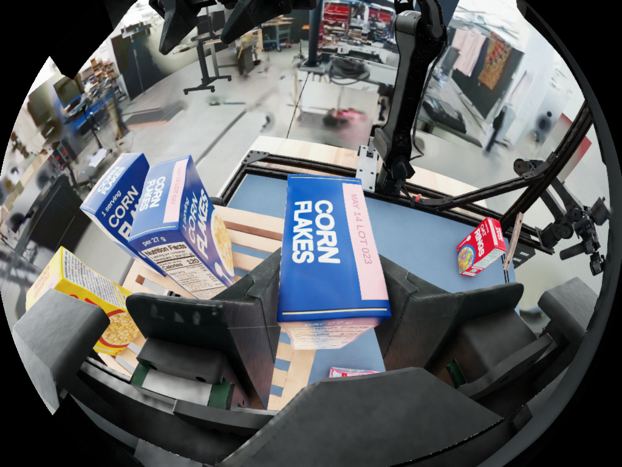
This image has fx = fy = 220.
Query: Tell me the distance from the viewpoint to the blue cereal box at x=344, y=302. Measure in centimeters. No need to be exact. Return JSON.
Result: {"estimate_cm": 7}
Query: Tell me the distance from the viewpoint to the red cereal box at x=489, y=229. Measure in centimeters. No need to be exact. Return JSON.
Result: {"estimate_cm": 32}
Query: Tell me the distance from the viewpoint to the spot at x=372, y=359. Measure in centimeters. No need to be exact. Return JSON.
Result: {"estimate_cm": 32}
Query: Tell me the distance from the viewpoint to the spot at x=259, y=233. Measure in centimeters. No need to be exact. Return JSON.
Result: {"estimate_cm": 26}
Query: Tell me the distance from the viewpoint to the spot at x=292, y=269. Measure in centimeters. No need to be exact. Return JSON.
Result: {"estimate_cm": 8}
